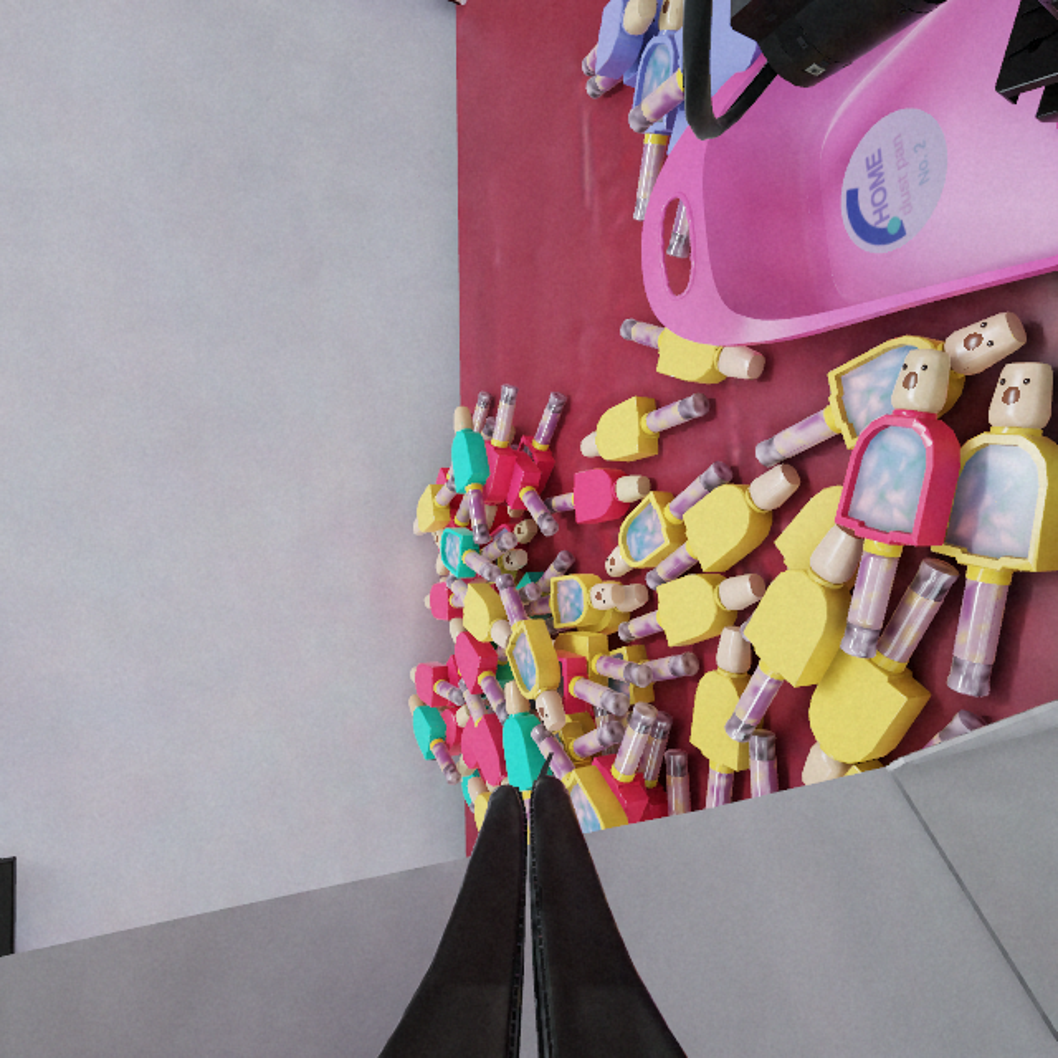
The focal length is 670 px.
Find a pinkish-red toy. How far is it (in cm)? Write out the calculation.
Location: (594, 501)
Edges: (591, 469), (603, 521)
Apparent span = √((603 − 591)² + (521 − 469)²) = 53 px
Actual span ≈ 5.8 cm
Distance from the camera = focal length × actual span / apparent span = 670 × 5.8 / 53 = 73.3 cm
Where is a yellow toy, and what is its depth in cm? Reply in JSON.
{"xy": [860, 726], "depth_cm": 44.6}
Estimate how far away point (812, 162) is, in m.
0.508
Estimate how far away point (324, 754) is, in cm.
101.8
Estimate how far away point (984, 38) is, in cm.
40.2
